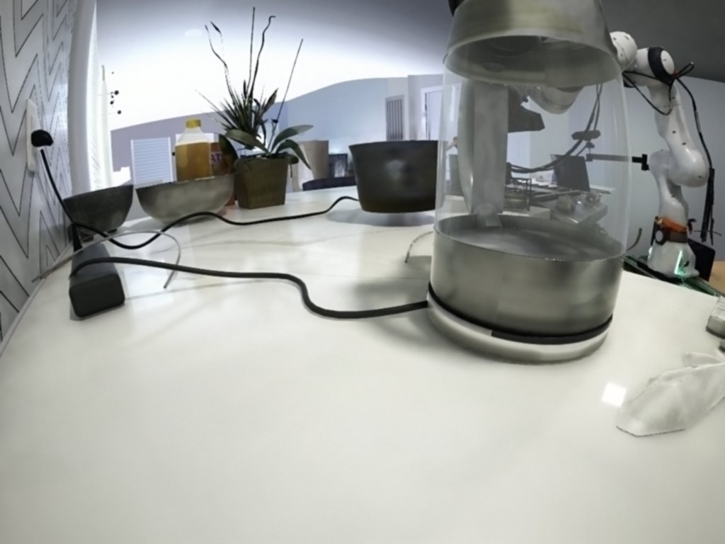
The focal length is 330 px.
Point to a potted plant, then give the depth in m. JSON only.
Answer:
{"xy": [253, 183], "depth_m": 0.856}

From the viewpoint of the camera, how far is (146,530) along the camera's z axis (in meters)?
0.080

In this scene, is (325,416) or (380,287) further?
(380,287)

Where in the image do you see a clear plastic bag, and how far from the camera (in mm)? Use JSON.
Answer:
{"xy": [700, 388], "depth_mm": 110}

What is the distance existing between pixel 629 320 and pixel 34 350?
20.65 inches

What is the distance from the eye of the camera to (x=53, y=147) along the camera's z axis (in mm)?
495

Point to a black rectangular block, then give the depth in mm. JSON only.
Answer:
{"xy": [90, 300], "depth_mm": 245}

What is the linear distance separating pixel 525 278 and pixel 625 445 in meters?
0.109

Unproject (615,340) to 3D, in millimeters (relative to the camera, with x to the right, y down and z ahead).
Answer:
(192, 52, 195)

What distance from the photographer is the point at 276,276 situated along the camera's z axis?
33.4cm

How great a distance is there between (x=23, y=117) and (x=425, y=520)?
674mm

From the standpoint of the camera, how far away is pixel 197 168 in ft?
2.384

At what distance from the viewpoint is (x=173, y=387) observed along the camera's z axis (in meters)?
0.168

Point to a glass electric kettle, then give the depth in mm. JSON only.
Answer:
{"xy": [534, 245], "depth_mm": 167}

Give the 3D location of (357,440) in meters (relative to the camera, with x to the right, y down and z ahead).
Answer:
(-0.002, 0.077, 0.138)

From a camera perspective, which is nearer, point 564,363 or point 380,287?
point 564,363

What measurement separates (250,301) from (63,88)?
3.147 ft

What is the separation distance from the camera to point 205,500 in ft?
0.328

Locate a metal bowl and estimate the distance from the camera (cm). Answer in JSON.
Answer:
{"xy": [201, 192], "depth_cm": 67.4}

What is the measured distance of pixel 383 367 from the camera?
0.193m

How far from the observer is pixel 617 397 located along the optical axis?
14.0 cm

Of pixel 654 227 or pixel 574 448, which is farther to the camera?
pixel 654 227
